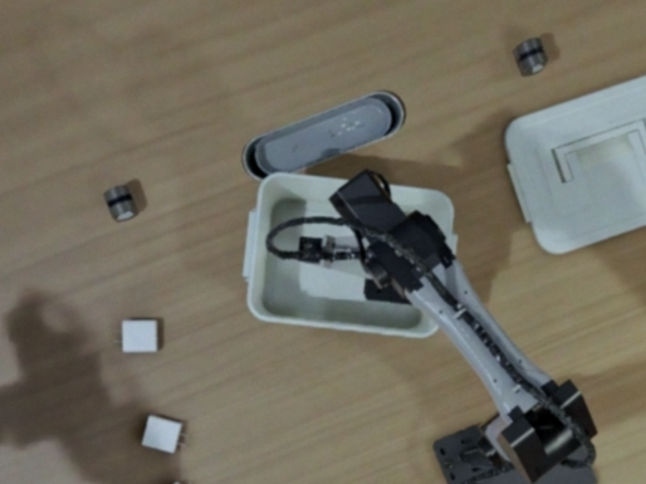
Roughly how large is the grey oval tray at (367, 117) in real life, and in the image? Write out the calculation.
Actual size ≈ 22.7 cm
Edges: (245, 166), (402, 106)
Size in the image = √((402 - 245)² + (166 - 106)²) = 168 px
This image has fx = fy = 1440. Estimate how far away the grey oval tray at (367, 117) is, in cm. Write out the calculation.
Distance from the camera = focal length · actual size / size in the image = 1440 · 22.7 / 168 = 194.6 cm
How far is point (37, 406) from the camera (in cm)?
191.1
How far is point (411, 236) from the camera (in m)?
1.50
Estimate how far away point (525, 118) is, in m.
1.94
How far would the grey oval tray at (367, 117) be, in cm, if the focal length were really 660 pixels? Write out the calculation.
Distance from the camera = focal length · actual size / size in the image = 660 · 22.7 / 168 = 89.2 cm
